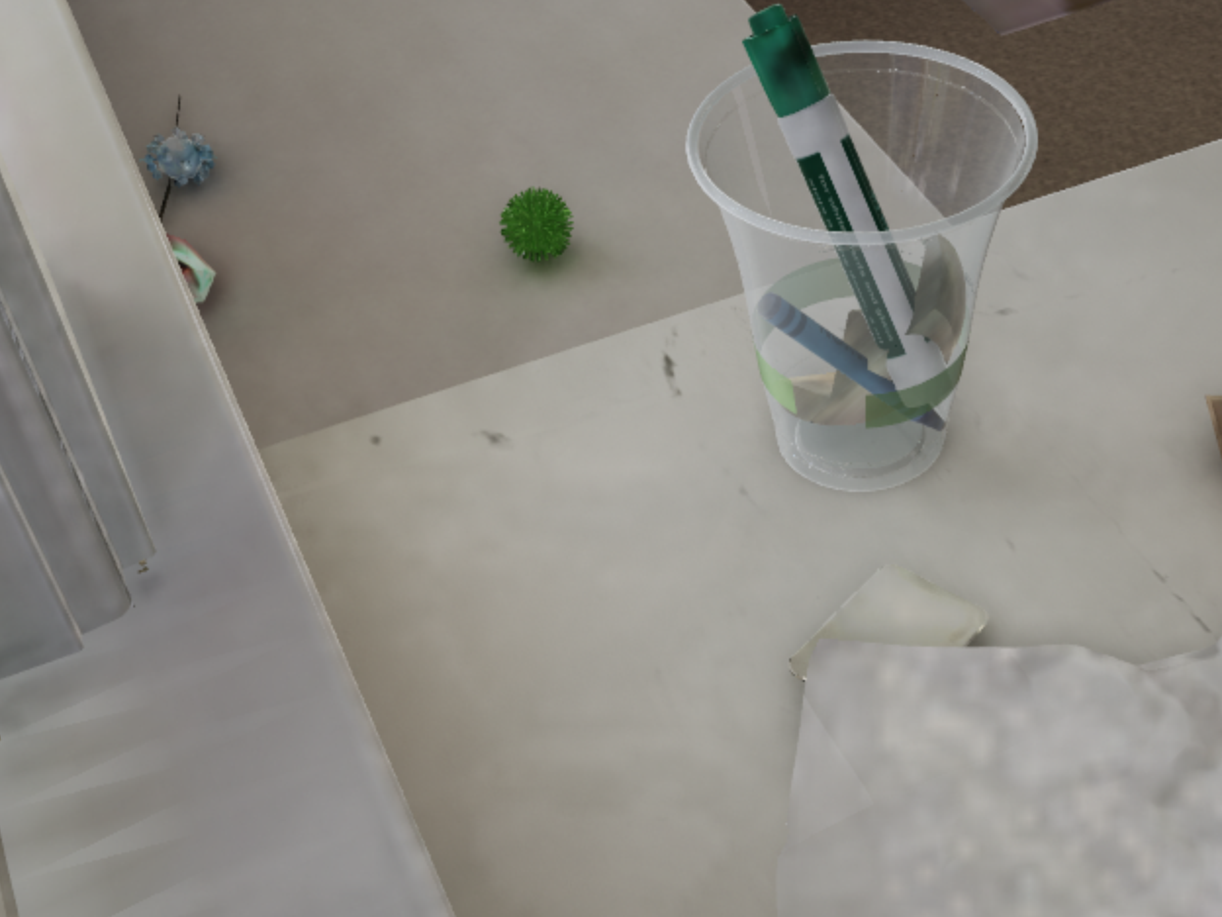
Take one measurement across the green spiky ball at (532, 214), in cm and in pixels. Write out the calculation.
Physical size ~ 3.7 cm
Edges: (521, 192), (553, 256)
Size in the image = sqrt((553 - 521)**2 + (256 - 192)**2) = 72 px
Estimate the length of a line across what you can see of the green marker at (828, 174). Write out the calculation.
Physical size ~ 1.7 cm
Edges: (807, 184), (861, 161)
Size in the image = sqrt((861 - 807)**2 + (184 - 161)**2) = 59 px
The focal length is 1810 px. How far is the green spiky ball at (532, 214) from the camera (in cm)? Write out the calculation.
Distance = focal length * physical size / size in the image = 1810 * 3.7 / 72 = 93.0 cm
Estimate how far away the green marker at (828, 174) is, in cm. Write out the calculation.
Distance = focal length * physical size / size in the image = 1810 * 1.7 / 59 = 52.2 cm
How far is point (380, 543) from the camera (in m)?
0.550
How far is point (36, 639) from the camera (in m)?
0.417
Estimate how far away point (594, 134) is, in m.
1.068
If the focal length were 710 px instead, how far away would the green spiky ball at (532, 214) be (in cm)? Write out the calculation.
Distance = focal length * physical size / size in the image = 710 * 3.7 / 72 = 36.5 cm
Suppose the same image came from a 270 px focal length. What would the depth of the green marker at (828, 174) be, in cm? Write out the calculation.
Distance = focal length * physical size / size in the image = 270 * 1.7 / 59 = 7.8 cm
